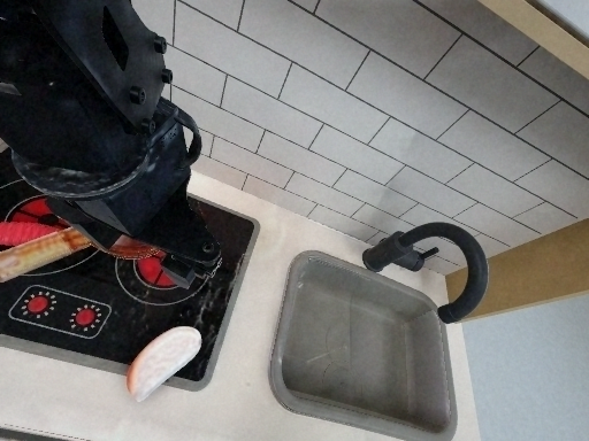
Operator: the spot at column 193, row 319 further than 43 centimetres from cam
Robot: nope
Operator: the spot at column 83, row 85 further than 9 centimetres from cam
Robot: nope
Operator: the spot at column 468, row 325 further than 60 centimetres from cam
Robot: yep
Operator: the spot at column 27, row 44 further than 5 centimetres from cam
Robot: yep
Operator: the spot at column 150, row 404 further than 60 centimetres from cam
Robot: nope
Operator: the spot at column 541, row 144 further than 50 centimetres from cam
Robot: nope
